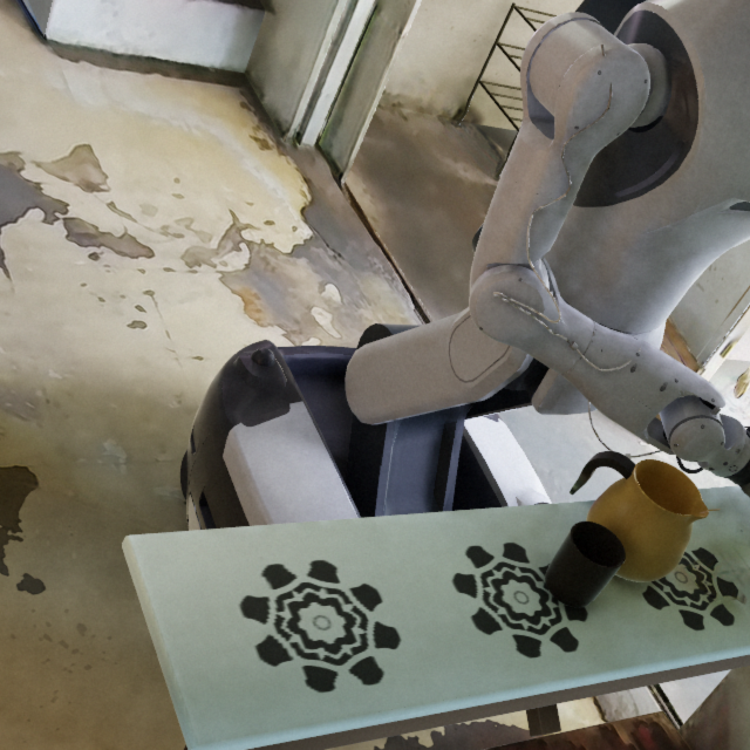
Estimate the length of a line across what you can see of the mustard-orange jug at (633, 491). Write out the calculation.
Physical span ≈ 16.3 cm
Edge pixels: (611, 451), (676, 566)
Span in the image = √((676 - 611)² + (566 - 451)²) = 132 px
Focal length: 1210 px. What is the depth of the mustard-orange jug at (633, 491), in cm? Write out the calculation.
Depth = focal length × physical span / span in the image = 1210 × 16.3 / 132 = 149.4 cm
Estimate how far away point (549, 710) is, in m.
1.42
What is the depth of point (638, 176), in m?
1.48
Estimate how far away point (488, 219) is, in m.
1.46
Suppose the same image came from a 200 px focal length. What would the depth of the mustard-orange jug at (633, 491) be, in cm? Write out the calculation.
Depth = focal length × physical span / span in the image = 200 × 16.3 / 132 = 24.7 cm
